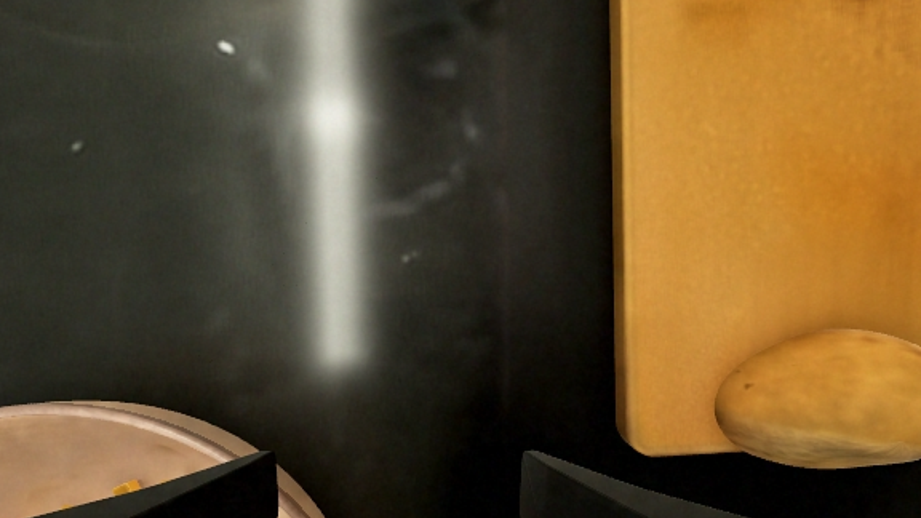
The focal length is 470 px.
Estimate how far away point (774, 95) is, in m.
0.157
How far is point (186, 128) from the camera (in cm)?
16.9
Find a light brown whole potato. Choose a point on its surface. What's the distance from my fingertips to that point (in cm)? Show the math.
Where the fingertips would meet: at (399, 480), depth ~ 9.6 cm
Light brown whole potato: at (830, 387), depth ~ 14.3 cm
Ahead = object depth - fingertip depth = 14.3 - 9.6 = 4.7 cm
Right of the fingertips ~ 13.0 cm
Down from the fingertips ~ -1.1 cm
Distance = sqrt(ahead**2 + right**2 + down**2) = sqrt(4.7**2 + 13.0**2 + (-1.1)**2) = 13.9 cm
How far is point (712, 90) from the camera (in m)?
0.157
